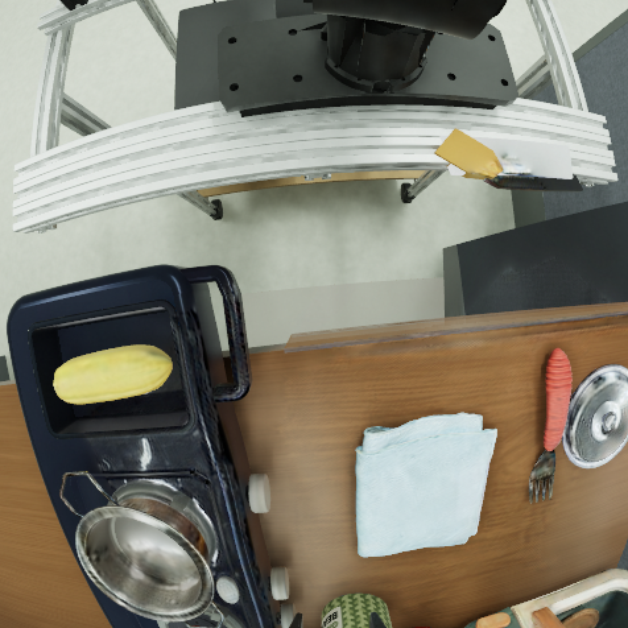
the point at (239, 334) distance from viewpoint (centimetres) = 21.5
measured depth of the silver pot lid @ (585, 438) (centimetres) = 25.3
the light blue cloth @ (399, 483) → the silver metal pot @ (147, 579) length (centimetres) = 19.9
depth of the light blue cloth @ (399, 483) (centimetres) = 24.9
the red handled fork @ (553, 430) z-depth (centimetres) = 24.1
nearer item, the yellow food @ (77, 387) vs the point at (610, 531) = yellow food @ (77, 387)
